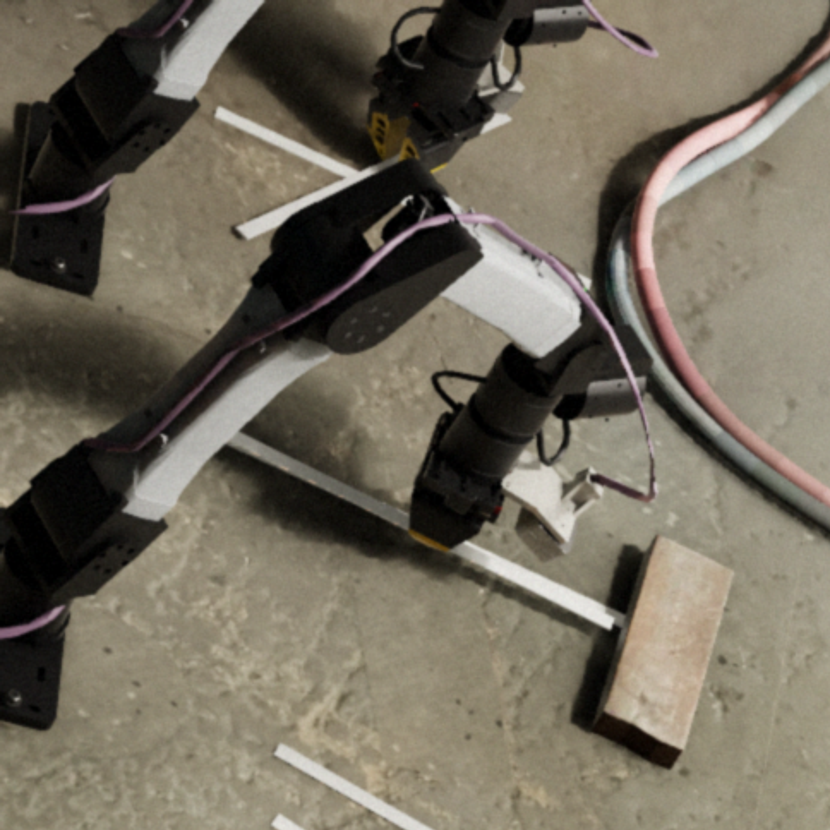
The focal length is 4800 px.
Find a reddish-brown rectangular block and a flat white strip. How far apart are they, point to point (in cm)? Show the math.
Reddish-brown rectangular block: at (666, 578), depth ≈ 382.3 cm
Flat white strip: at (383, 511), depth ≈ 373.5 cm
Gap in the image plane ≈ 22.3 cm
Depth gap = 382.3 − 373.5 = 8.8 cm
Total distance = √(gap in the image plane² + depth gap²) = √(22.3² + 8.8²) = 24.0 cm
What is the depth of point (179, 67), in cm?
374.2
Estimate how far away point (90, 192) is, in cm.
379.9
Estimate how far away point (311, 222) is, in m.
3.377
